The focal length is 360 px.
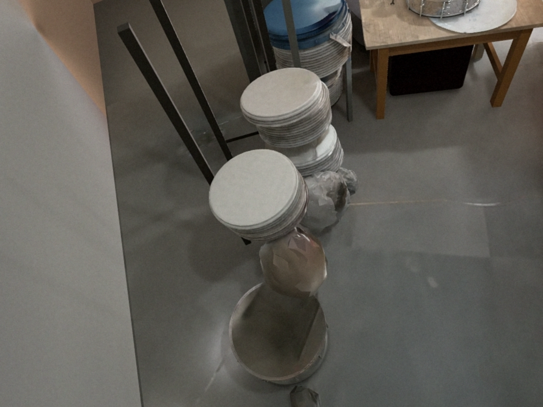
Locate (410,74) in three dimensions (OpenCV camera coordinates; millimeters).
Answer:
(721, -672, 1890)

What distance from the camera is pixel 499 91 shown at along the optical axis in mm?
1767

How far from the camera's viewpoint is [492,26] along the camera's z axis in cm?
149.4

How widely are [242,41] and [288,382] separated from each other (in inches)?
61.53

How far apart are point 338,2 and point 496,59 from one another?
919 mm

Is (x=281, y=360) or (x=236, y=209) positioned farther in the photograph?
(x=281, y=360)

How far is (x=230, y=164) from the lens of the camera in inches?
49.03

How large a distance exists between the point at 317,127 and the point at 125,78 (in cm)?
193.3

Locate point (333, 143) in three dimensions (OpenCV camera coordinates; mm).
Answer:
(255, -244, 1488)

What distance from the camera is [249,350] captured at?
1.261m

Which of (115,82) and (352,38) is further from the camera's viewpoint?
(115,82)

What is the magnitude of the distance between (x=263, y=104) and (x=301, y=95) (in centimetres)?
13.8

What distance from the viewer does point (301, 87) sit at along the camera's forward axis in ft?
4.261

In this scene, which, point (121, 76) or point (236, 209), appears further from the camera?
point (121, 76)

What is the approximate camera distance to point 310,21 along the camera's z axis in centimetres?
145.7

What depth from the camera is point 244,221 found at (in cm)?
111.0

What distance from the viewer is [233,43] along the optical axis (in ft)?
8.675

